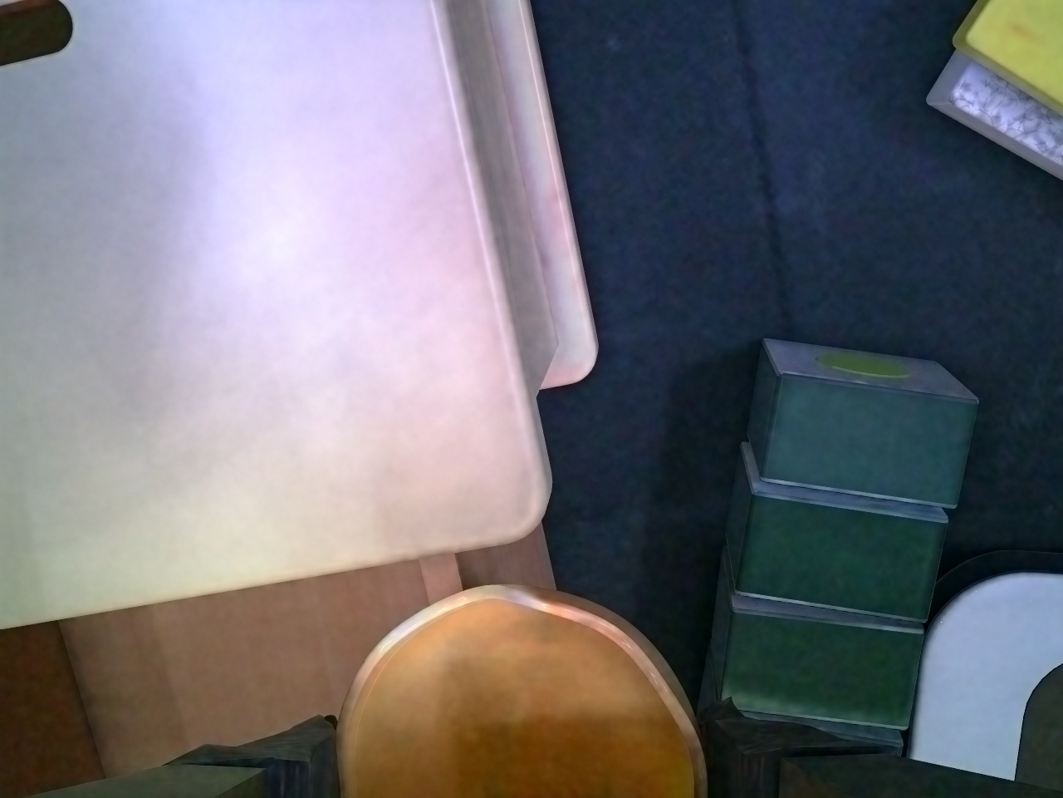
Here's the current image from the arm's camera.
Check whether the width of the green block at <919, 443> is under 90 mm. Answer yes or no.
Yes
